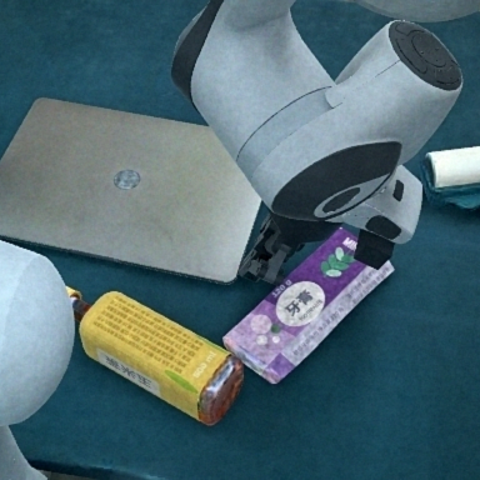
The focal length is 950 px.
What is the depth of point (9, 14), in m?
1.28
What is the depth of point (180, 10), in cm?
126.9
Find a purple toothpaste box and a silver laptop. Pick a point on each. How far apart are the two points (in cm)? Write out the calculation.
Purple toothpaste box: pixel (343, 288), depth ≈ 94.7 cm
Silver laptop: pixel (110, 213), depth ≈ 102.9 cm
Offset across the image ≈ 25.2 cm
Depth offset = 102.9 − 94.7 = 8.2 cm
Total distance = √(offset across the image² + depth offset²) = √(25.2² + 8.2²) = 26.5 cm
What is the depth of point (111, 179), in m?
1.06
